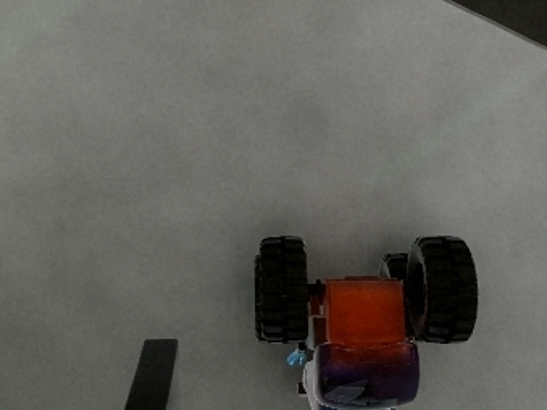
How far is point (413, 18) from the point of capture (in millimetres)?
234

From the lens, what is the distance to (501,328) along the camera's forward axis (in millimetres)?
248

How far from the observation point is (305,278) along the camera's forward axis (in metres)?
0.18

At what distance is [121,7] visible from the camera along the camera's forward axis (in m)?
0.23

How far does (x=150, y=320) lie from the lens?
0.24 meters

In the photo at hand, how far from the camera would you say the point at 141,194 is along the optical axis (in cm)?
23.7

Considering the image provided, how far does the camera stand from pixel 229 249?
24.0cm

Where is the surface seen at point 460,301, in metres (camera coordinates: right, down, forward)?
(0.045, 0.023, 0.181)

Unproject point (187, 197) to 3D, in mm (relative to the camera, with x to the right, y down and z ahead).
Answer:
(-28, -2, 238)

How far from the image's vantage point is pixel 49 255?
9.38 inches

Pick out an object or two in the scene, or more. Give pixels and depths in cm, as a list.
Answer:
- purple toy car (386, 305): 18.4 cm
